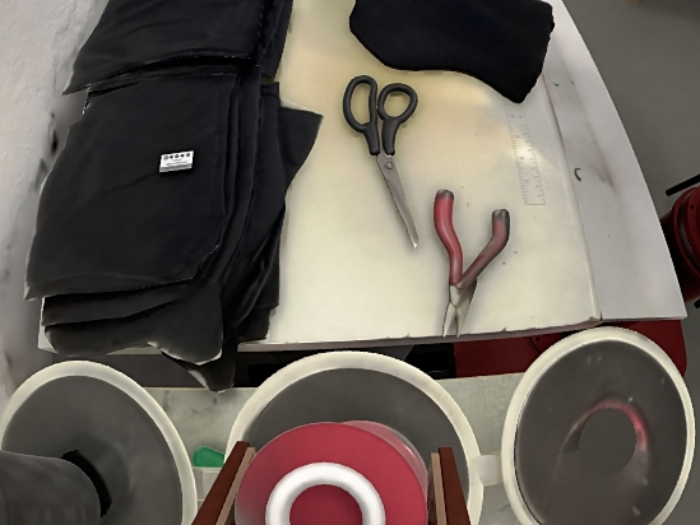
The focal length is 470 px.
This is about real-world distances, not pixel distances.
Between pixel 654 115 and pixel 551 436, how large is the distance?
1634 millimetres

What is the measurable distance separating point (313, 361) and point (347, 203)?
215 mm

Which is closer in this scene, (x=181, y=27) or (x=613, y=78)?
(x=181, y=27)

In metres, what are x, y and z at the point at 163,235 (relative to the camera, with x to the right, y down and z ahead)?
(-0.145, -0.022, 0.346)

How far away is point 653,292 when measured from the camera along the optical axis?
43.5 centimetres

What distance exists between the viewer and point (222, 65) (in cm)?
41.2

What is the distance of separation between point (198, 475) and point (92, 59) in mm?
442

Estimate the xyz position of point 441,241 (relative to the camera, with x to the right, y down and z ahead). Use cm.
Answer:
(7.5, -1.8, 38.1)

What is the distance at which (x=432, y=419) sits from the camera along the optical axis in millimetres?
210

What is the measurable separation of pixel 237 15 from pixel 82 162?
0.209 meters

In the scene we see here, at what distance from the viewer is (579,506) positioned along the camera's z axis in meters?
0.190

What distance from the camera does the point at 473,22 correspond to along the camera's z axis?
18.15 inches

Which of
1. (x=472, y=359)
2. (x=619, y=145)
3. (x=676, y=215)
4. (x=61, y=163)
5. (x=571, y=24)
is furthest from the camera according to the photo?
(x=472, y=359)

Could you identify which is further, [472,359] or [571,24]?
[472,359]

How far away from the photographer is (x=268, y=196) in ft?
1.247

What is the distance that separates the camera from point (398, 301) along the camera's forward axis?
0.373 m

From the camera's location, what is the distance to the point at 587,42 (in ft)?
4.819
